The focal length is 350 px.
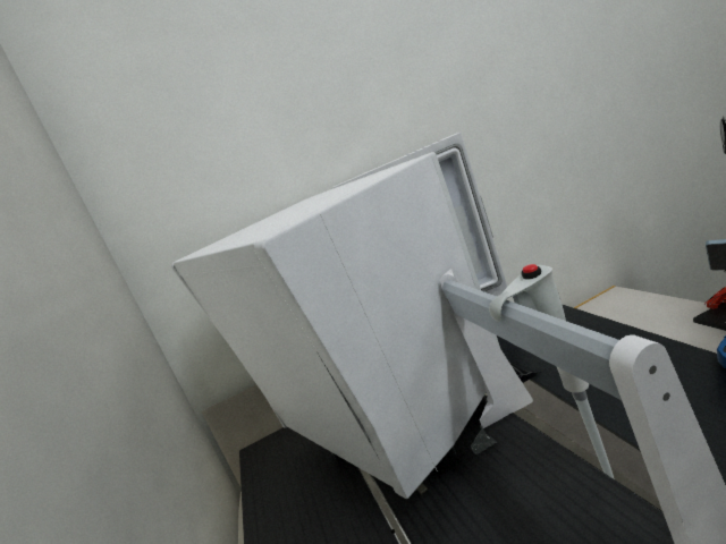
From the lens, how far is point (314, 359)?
38.6 cm

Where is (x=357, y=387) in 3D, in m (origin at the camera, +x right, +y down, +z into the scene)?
(-0.006, 0.127, 0.381)

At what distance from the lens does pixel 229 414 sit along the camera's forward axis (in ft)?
2.494

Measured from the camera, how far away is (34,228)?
448 millimetres

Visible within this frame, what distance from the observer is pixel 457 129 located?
85.8 cm

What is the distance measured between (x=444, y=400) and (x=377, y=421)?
13.1 centimetres

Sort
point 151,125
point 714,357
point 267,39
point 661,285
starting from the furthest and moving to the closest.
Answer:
point 661,285 > point 267,39 > point 151,125 > point 714,357

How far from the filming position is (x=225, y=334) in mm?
580

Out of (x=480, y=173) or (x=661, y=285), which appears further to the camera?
(x=661, y=285)

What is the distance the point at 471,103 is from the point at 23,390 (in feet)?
3.144

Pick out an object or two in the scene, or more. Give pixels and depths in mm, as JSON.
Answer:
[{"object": "incubator", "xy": [305, 326], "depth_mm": 353}]

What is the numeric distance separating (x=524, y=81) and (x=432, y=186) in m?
0.649

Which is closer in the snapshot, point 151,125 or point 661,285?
point 151,125

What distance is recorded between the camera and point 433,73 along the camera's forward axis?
81.6cm

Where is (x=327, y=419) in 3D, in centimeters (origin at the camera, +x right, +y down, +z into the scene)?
(-4.9, 20.2, 47.1)

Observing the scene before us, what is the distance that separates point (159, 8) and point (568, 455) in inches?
38.27

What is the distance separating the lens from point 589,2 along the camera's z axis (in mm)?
942

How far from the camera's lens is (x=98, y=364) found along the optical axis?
0.464m
